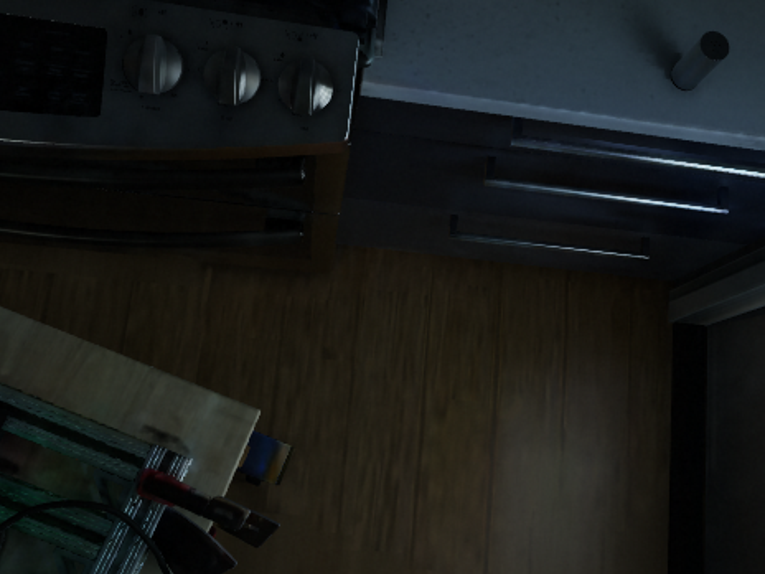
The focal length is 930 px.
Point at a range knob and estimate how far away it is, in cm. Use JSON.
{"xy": [302, 84], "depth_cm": 87.0}
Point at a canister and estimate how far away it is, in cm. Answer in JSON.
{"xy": [716, 50], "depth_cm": 93.8}
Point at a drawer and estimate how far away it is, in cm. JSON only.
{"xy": [747, 208], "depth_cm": 135.3}
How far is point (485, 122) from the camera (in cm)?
108.2
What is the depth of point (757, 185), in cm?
124.8
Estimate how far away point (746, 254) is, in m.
1.62
